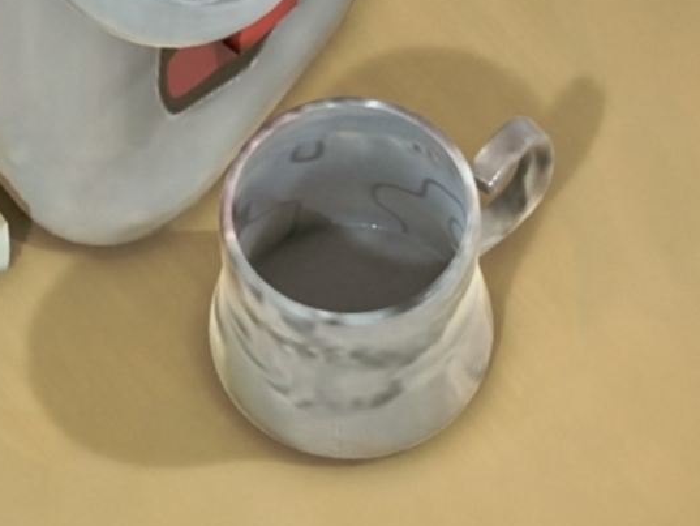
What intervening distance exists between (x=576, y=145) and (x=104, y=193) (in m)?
0.19

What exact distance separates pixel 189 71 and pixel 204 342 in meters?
0.10

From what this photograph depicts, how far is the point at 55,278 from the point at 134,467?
87mm

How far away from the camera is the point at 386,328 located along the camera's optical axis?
1815mm

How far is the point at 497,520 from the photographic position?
188.5 cm

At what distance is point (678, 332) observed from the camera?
6.301 feet

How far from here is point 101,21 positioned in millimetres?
1775

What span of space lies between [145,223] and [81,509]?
0.12m

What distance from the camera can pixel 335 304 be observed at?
1.92m

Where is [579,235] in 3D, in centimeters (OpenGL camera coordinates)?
(8.8, 1.1, -194.0)

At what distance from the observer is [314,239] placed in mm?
1938

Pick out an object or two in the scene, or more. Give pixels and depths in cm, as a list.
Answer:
- grey marbled mug [359,333]: 181.5 cm

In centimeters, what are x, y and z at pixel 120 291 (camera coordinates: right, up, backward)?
(-8.8, -1.1, -193.0)

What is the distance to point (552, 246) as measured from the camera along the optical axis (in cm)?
193.8

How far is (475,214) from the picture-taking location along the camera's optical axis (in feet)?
6.00
